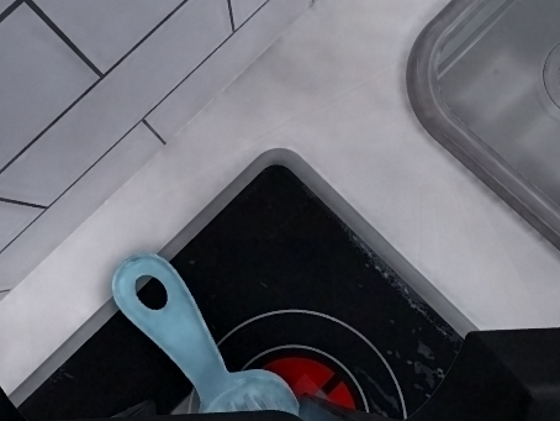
From where the camera stands, is point [559, 103] or the light blue utensil located at [199, 350] closer? light blue utensil located at [199, 350]
i need the depth for point [405, 68]
(in centimeters) A rough figure will do. Leave out the unit. 19
Tell me how far into the scene point [257, 245] sits, measured from the camera. (in centimeters) A rough figure will do. Leave out the unit. 17
